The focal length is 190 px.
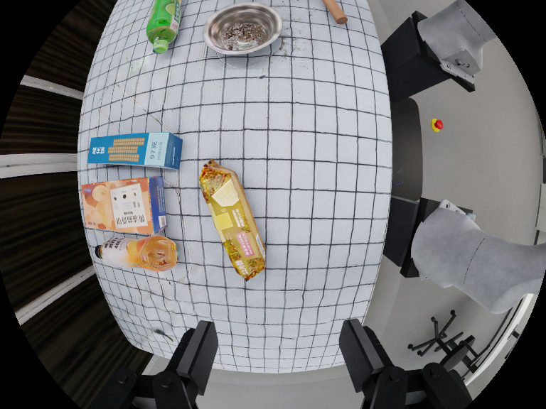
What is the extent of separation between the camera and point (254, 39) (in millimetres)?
258

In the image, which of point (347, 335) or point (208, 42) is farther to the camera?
point (208, 42)

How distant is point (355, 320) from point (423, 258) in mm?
322

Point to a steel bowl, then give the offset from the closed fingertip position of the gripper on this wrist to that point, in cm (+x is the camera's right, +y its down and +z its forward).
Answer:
(267, 16), offset (-1.3, -39.9, 13.5)

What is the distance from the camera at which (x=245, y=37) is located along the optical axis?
0.841 feet

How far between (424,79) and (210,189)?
62.1 centimetres

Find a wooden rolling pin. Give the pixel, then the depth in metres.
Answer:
(336, 11), 0.225 metres

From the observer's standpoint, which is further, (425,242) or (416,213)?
(416,213)

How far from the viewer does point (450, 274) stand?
213 mm

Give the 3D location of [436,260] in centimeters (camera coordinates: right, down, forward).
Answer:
(29.3, 10.2, 25.0)

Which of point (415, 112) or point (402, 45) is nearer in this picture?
point (402, 45)

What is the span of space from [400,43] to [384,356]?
25.08 inches

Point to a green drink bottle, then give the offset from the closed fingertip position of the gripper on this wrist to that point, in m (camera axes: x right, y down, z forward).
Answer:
[170, 20], offset (-0.192, -0.409, 0.113)

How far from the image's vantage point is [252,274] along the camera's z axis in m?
0.278

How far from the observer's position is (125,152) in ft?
0.807

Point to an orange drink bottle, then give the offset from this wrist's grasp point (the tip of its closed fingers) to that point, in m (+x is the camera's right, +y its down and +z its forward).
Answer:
(129, 249), offset (-0.258, 0.009, 0.182)

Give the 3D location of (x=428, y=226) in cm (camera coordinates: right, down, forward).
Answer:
(29.9, 4.2, 28.7)

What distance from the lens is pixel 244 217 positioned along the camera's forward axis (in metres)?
0.265

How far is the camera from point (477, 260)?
161mm

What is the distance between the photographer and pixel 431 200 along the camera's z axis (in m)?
0.293

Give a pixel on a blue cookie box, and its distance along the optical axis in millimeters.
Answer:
[130,145], 245 millimeters

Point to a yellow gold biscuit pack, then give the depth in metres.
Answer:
(239, 250), 0.271 metres

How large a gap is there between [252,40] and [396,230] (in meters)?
0.490
